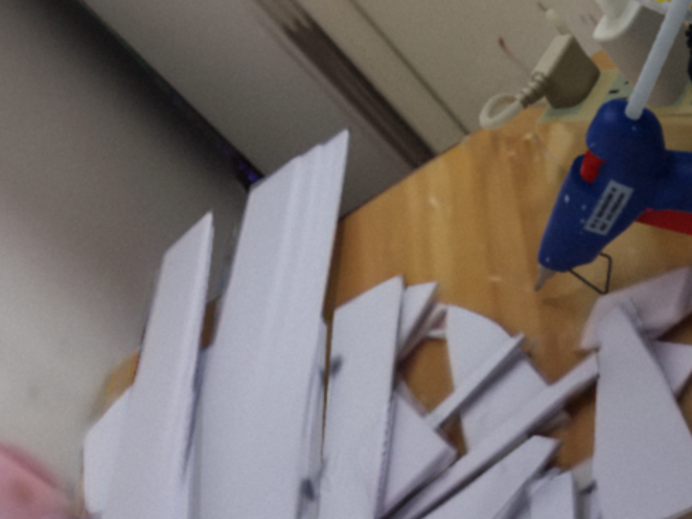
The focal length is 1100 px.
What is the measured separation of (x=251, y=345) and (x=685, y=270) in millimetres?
292

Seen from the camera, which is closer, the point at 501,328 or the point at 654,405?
the point at 654,405

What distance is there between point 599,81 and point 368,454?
0.24 meters

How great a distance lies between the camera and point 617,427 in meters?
0.47

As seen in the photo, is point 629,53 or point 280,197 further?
point 280,197

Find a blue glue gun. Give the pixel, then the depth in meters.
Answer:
(613, 170), 0.478 meters

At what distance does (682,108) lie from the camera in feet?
1.78

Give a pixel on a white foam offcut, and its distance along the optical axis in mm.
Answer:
(644, 464), 450 mm

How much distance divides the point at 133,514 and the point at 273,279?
18.8cm

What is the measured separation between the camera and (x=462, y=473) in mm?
515

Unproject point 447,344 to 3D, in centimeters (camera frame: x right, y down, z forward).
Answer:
(5.5, 4.6, 59.1)

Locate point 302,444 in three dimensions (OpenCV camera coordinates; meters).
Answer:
(-0.024, 0.100, 0.593)

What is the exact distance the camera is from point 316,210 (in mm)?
772

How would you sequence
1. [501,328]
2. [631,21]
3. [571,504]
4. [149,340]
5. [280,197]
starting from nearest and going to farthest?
[571,504], [631,21], [501,328], [149,340], [280,197]

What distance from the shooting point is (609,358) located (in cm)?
50.1

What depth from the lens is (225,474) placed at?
2.031ft

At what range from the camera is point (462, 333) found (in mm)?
590

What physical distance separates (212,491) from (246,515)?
0.04m

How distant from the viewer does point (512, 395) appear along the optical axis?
531 millimetres
